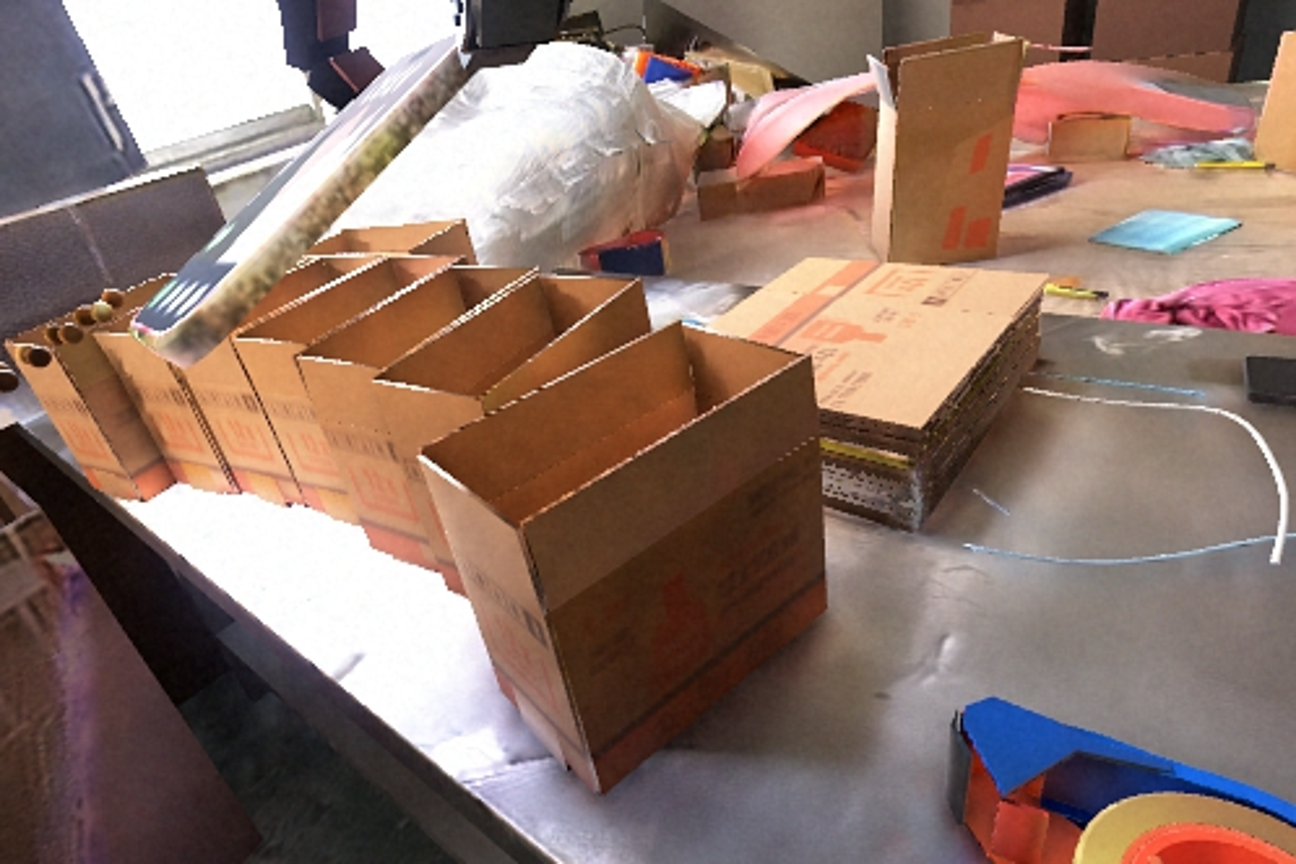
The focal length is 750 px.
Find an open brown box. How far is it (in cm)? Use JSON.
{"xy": [625, 553], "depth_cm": 38.8}
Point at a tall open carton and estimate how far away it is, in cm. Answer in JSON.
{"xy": [940, 191], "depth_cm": 107.1}
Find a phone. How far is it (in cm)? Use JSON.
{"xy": [428, 71], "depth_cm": 28.6}
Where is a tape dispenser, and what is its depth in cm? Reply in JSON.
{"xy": [1182, 828], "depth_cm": 31.4}
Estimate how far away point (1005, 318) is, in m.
0.653
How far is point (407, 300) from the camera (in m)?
0.700
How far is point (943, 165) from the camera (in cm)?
105.1
